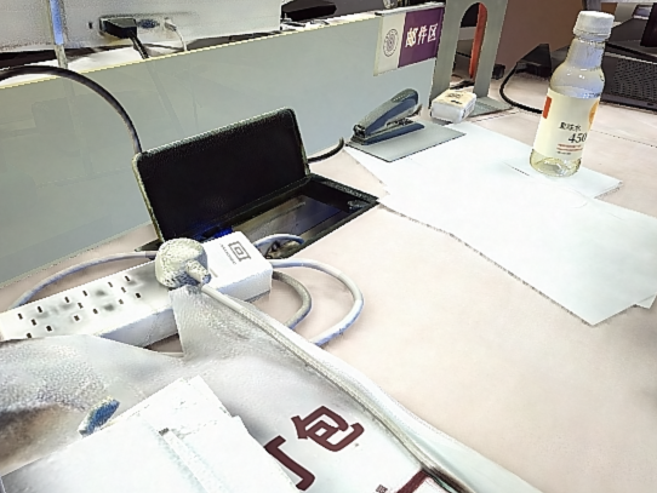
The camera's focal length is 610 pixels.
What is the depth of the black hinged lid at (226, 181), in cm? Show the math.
True size ≈ 9.4 cm
Edge pixels: (210, 131), (237, 216)
Size in the image = √((237 - 210)² + (216 - 131)²) = 89 px
Depth = focal length · true size / size in the image = 610 · 9.4 / 89 = 64.4 cm
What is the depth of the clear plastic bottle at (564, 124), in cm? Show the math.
True size ≈ 17.3 cm
Edge pixels: (550, 175), (590, 37)
Size in the image = √((590 - 550)² + (175 - 37)²) = 144 px
Depth = focal length · true size / size in the image = 610 · 17.3 / 144 = 73.3 cm
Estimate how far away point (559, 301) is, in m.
0.552
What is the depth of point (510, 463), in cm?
39.1
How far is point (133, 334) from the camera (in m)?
0.437
